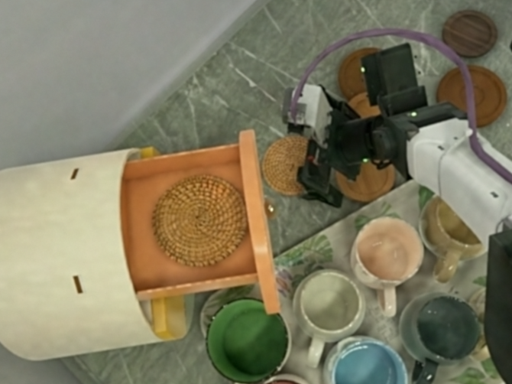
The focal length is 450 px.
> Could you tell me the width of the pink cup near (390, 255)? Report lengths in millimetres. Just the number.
82
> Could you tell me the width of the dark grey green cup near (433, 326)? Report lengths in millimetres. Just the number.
99
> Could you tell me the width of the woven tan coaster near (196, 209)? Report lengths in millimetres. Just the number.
108
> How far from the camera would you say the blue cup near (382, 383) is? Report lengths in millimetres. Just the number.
618
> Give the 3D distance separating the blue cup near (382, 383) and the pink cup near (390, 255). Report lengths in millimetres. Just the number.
181
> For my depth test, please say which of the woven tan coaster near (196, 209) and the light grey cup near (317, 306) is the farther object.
light grey cup
